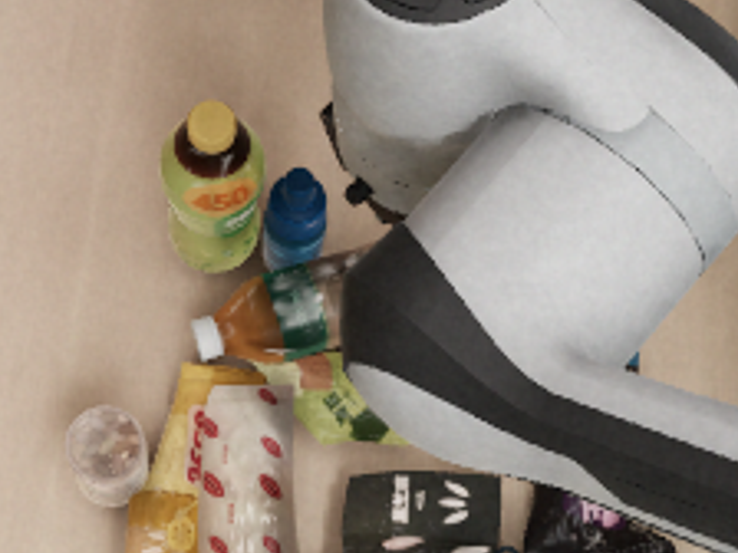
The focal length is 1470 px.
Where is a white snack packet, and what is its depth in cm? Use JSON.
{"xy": [238, 531], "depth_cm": 98.1}
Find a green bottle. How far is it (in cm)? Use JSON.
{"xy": [212, 209], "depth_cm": 96.8}
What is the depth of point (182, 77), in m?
1.139
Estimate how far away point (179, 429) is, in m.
1.019
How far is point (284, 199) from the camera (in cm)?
98.6
